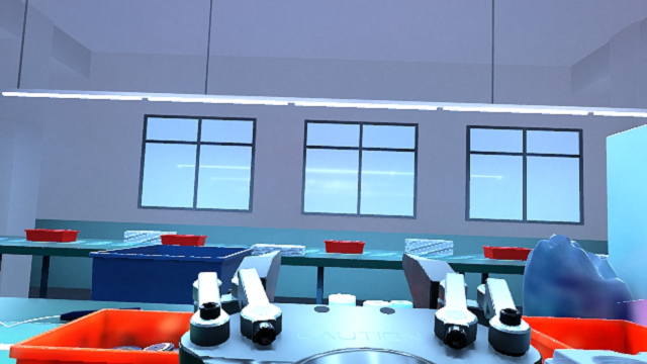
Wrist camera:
Who's farther from the camera here, the spot at x=532, y=354 or the spot at x=100, y=285?
spot at x=100, y=285
Who's farther from the camera here, the spot at x=259, y=295 or the spot at x=122, y=360?
spot at x=122, y=360
Who's farther from the camera here, the spot at x=284, y=358 or the spot at x=191, y=291?
spot at x=191, y=291
Depth to the spot at x=620, y=222, please. (Unit: m) Leave out the unit.
1.154
Give me the direct distance from the spot at x=259, y=295 to the spot at x=620, y=222. (Unit: m) Leave out the unit.
1.284
